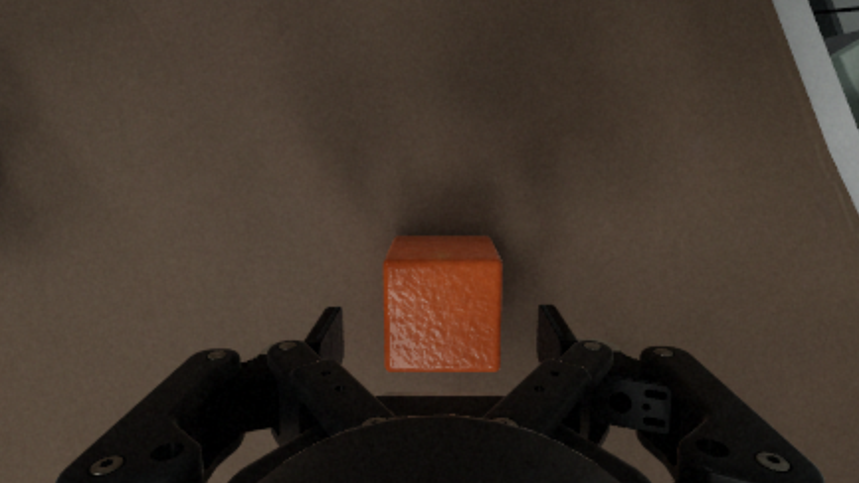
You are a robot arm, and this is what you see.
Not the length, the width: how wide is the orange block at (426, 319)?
~4.8 centimeters
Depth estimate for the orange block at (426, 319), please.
~20.6 centimeters
